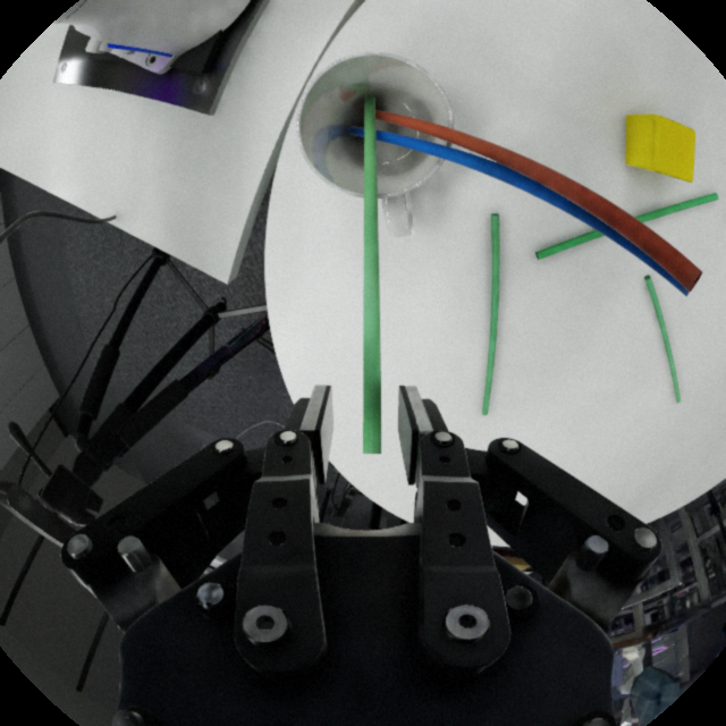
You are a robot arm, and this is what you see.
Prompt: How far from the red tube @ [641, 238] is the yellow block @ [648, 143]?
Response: 8.3 in.

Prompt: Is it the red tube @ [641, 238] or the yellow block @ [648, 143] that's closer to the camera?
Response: The red tube.

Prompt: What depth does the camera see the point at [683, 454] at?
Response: 14.9 in.

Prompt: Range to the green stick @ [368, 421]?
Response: 5.3 in.

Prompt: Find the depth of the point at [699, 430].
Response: 13.3 in.

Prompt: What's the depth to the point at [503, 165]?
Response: 4.5 in.

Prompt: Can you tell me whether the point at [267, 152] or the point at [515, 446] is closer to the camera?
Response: The point at [515, 446].

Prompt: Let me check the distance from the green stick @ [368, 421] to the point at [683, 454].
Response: 27.3 in.

